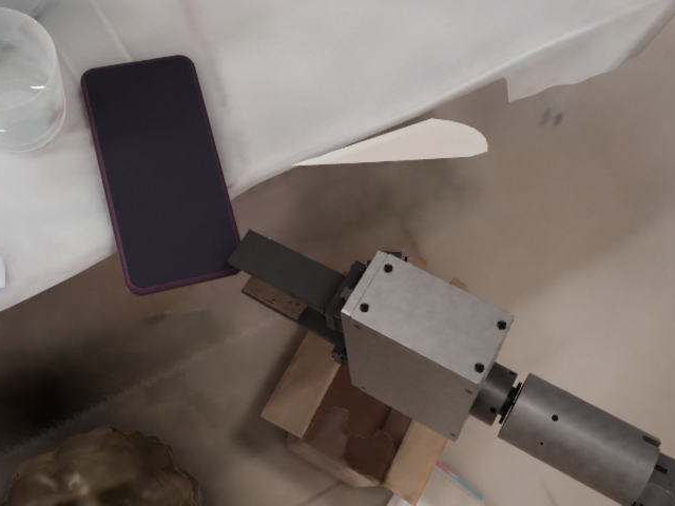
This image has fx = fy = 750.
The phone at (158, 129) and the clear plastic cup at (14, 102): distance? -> Roughly 9.7 centimeters
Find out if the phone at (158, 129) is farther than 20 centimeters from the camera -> Yes
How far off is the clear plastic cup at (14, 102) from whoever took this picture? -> Roughly 50.4 centimeters
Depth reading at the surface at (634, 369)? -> Roughly 111.8 centimeters
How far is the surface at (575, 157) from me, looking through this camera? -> Roughly 119.5 centimeters
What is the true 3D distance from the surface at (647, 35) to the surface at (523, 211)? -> Roughly 44.1 centimeters
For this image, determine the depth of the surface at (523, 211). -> Roughly 114.8 centimeters
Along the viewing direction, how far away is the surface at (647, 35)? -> Roughly 73.2 centimeters
